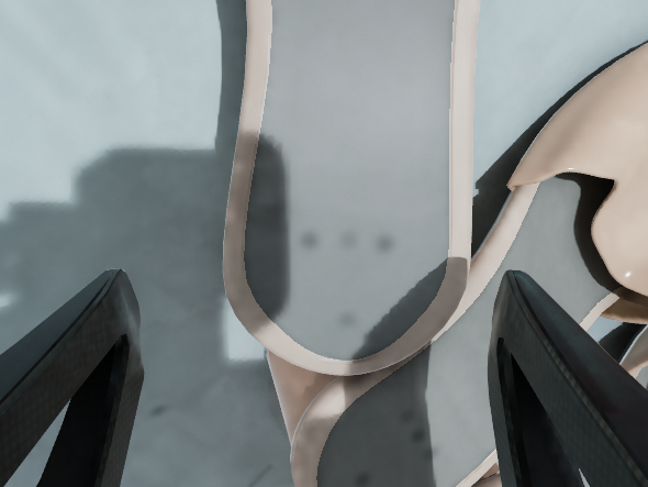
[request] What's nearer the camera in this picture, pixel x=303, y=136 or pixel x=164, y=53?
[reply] Pixel x=303, y=136.
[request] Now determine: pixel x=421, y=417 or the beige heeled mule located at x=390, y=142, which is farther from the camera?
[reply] Pixel x=421, y=417.
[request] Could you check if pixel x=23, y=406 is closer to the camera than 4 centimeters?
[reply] No.
